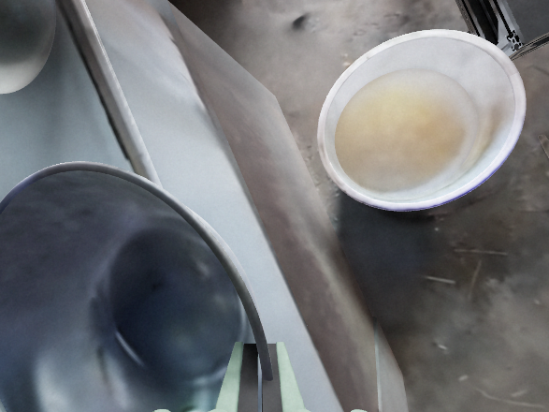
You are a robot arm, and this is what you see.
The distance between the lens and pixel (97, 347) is 0.234 m.
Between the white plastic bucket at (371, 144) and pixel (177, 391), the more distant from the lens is the white plastic bucket at (371, 144).
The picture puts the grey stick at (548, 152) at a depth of 0.761 m.
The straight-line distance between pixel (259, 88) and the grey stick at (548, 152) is 0.726 m.
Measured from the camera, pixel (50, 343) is 0.219 m away.
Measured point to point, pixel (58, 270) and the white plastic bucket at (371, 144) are 0.637 m apart.
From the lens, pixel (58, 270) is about 0.219 m away.
